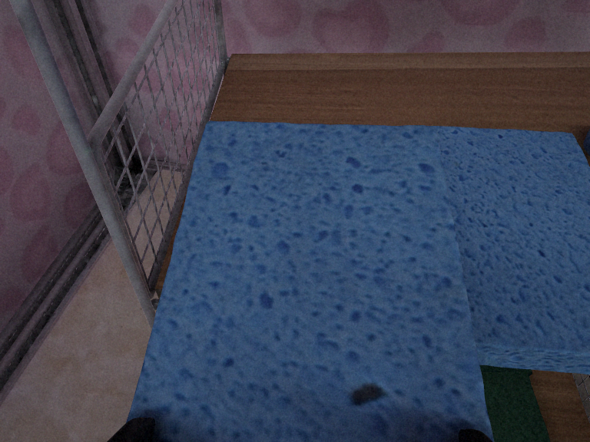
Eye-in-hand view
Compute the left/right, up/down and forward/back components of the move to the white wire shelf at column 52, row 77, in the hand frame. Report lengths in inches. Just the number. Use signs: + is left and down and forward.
[2.4, -2.5, 1.9]
